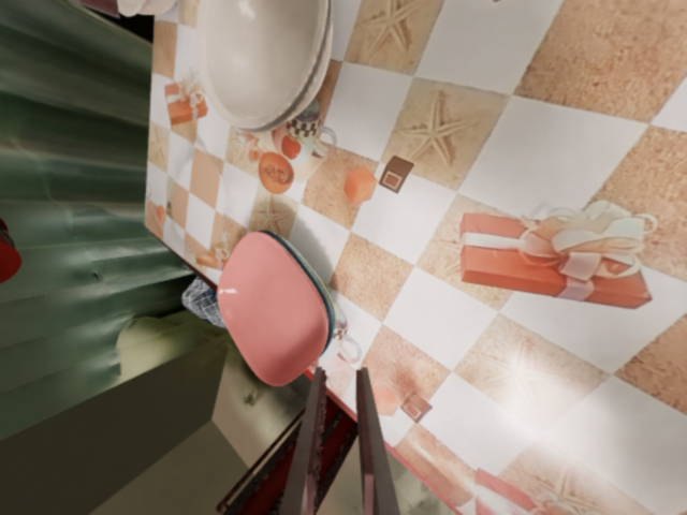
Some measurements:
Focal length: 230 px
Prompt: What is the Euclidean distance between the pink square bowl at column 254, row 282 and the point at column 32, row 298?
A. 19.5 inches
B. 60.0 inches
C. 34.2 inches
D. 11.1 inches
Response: C

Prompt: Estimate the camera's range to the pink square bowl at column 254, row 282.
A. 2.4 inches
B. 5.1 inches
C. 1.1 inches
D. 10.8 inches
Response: D

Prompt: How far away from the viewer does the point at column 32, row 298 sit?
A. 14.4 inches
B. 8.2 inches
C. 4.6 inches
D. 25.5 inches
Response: D

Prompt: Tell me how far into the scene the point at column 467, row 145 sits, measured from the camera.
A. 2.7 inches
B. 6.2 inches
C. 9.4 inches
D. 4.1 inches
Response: B

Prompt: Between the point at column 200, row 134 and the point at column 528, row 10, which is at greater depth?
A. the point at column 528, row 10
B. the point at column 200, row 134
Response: B

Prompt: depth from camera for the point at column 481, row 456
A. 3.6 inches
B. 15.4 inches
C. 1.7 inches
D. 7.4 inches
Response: D

